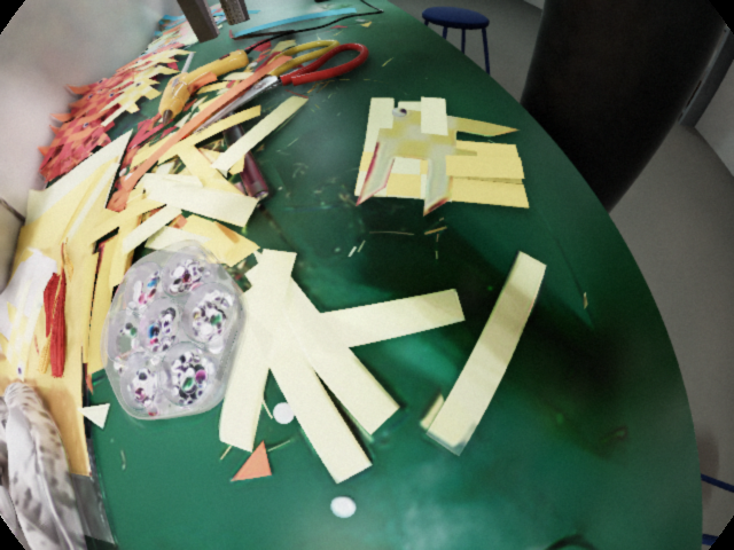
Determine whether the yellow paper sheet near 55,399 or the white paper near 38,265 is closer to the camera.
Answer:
yellow paper sheet
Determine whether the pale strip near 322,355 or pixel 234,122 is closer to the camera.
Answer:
pale strip near 322,355
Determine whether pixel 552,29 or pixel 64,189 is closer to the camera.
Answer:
pixel 552,29
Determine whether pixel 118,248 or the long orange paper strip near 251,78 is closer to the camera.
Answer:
pixel 118,248
